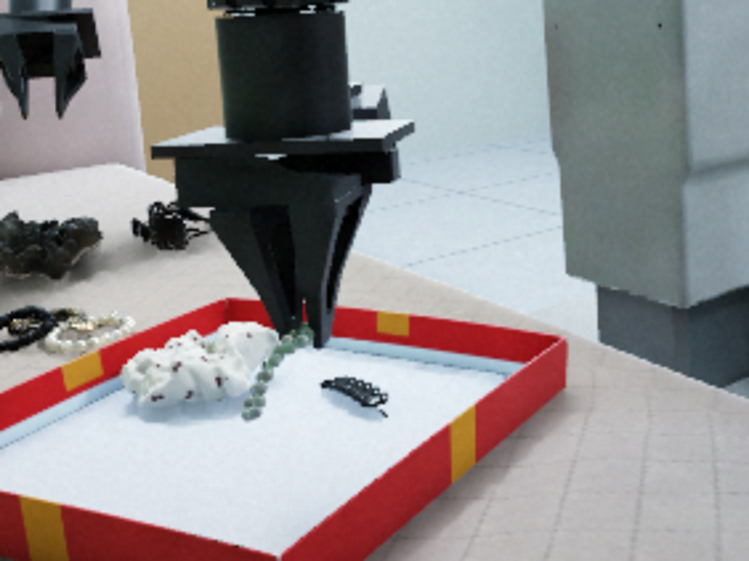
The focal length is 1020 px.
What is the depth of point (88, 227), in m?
0.97
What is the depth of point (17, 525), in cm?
44.9
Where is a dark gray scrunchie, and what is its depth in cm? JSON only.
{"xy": [11, 240], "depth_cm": 96.3}
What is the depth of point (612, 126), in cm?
93.9
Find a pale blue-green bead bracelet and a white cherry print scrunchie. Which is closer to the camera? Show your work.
Pale blue-green bead bracelet: at (290, 349), depth: about 45.1 cm
White cherry print scrunchie: at (155, 370), depth: about 60.7 cm
Compare the depths: 45.1 < 60.7
Closer: pale blue-green bead bracelet
